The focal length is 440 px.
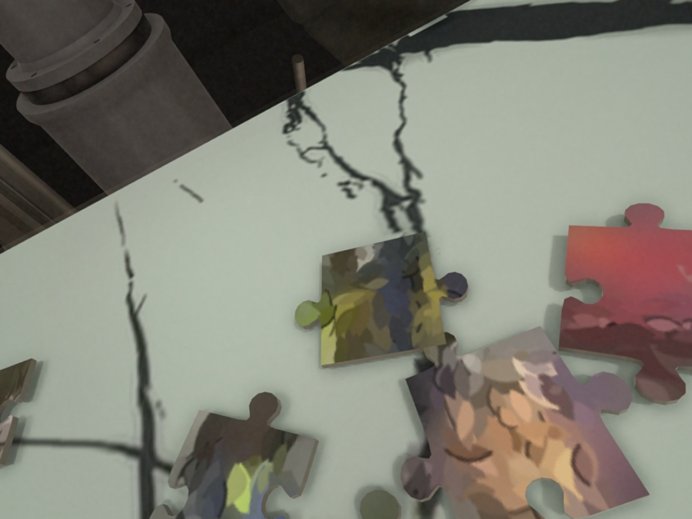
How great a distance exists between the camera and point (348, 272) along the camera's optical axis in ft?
0.383

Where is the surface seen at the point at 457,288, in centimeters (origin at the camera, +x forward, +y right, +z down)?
(10.3, 2.6, 0.7)

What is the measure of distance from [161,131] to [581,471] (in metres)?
0.441

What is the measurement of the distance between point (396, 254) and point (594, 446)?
0.059 metres

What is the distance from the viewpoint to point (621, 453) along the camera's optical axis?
0.075 metres

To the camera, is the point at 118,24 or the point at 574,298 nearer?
the point at 574,298

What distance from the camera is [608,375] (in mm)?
82

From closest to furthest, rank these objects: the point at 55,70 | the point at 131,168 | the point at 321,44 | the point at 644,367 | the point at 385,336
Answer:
the point at 644,367 < the point at 385,336 < the point at 55,70 < the point at 131,168 < the point at 321,44

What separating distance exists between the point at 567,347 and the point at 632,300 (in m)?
0.017

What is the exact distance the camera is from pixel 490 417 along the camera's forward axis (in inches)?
3.33

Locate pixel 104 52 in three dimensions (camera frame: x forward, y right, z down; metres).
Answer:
(0.376, -0.204, -0.175)

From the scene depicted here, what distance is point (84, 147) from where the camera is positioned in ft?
1.367

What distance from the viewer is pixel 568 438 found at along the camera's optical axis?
7.8 cm

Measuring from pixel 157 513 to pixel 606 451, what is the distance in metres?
0.089

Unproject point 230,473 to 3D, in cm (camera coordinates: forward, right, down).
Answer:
(9.5, -2.5, 4.6)

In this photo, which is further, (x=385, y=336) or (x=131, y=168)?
(x=131, y=168)

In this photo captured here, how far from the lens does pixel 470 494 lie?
0.078 m

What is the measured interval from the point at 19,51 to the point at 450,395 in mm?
455

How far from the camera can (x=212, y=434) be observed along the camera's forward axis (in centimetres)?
10.1

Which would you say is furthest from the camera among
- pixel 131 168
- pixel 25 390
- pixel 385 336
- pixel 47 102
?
pixel 131 168

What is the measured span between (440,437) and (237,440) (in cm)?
4.5

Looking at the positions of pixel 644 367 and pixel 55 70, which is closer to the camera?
pixel 644 367

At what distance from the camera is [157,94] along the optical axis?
0.411m
